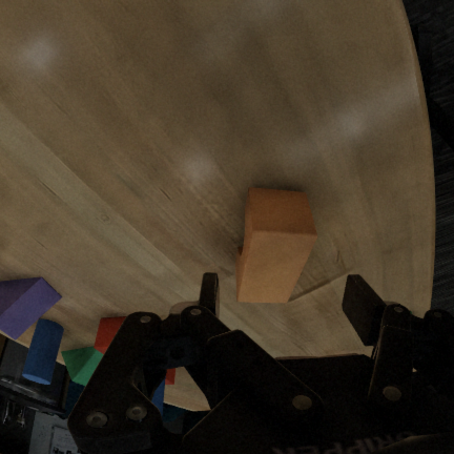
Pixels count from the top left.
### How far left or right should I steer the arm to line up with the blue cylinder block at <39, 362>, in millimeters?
For the blue cylinder block at <39, 362>: 253 mm to the left.

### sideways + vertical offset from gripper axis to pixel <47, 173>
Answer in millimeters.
The alignment correction needed for pixel <47, 173> in the tool frame is 147 mm to the left and 61 mm up.

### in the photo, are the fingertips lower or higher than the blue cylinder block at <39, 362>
The fingertips are higher in the photo.

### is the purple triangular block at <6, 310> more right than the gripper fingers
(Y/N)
N.

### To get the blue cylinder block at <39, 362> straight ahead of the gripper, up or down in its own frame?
For pointing at the blue cylinder block at <39, 362>, the required vertical shift in the end effector's frame is down.

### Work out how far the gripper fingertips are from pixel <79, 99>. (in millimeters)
Around 149 mm, I'd say.

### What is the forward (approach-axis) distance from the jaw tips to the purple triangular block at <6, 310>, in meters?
About 0.065 m, forward only.

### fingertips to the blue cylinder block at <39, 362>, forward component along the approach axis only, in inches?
3.7 in in the pointing direction.

